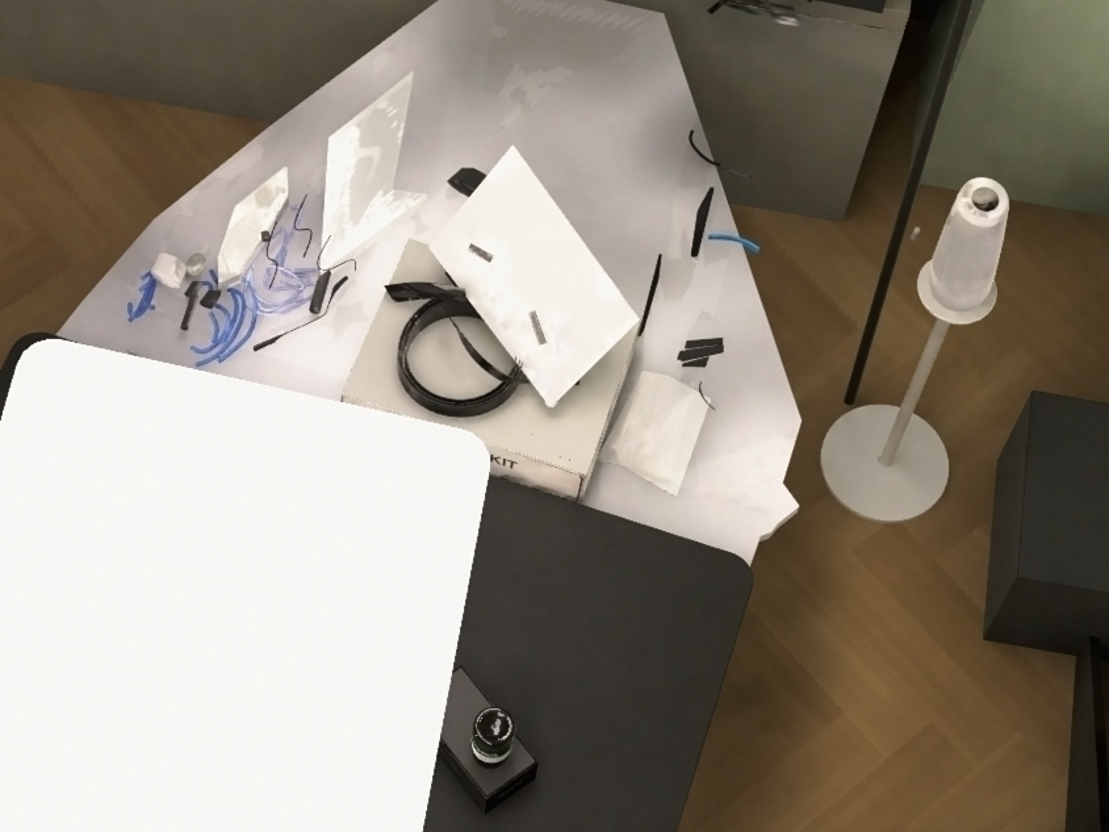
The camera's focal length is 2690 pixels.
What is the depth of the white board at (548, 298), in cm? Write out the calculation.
True size: about 34.5 cm
Endpoints: (470, 196), (596, 361)
Apparent size = sqrt((596 - 470)^2 + (361 - 196)^2) = 208 px
Distance from the camera = focal length * true size / apparent size = 2690 * 34.5 / 208 = 446.2 cm
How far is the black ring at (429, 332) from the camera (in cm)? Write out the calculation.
True size: about 27.9 cm
Endpoints: (392, 284), (490, 411)
Apparent size = sqrt((490 - 392)^2 + (411 - 284)^2) = 160 px
Distance from the camera = focal length * true size / apparent size = 2690 * 27.9 / 160 = 469.1 cm
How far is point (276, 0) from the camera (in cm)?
525.1
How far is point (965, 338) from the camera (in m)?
5.57
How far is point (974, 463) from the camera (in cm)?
543.1
